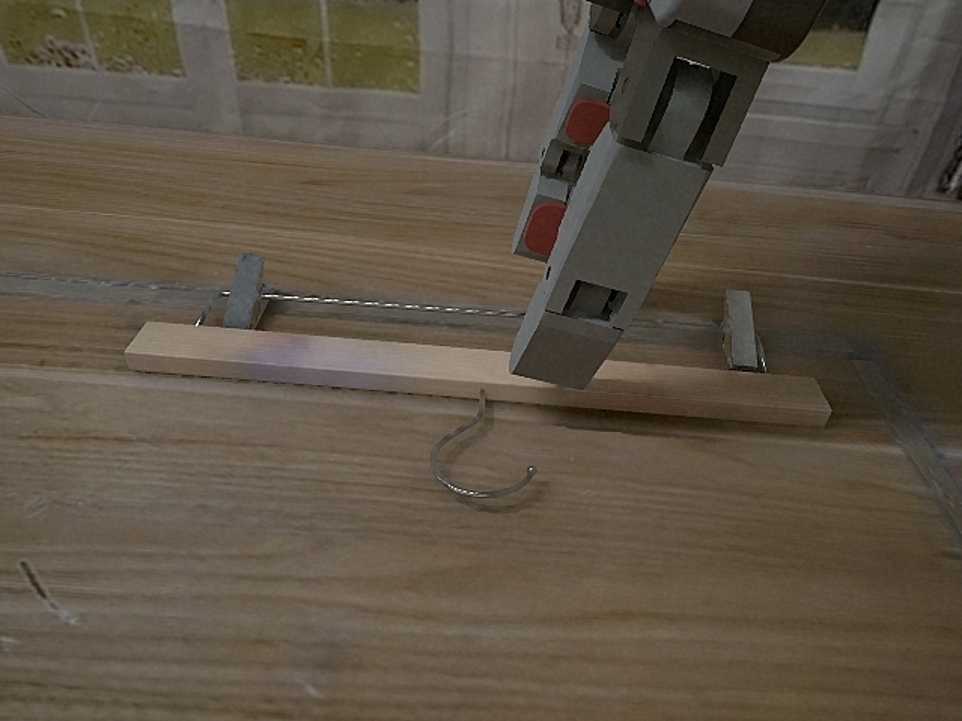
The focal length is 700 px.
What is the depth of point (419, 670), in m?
0.240
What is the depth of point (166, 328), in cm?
36.1
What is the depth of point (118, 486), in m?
0.294
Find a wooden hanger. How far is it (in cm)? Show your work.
Pixel: (334, 354)
Opposite edges: (126, 357), (832, 411)
Apparent size = √((832 - 126)² + (411 - 357)²) = 708 px
Actual size ≈ 35.2 cm
Depth = focal length × actual size / apparent size = 700 × 35.2 / 708 = 34.8 cm
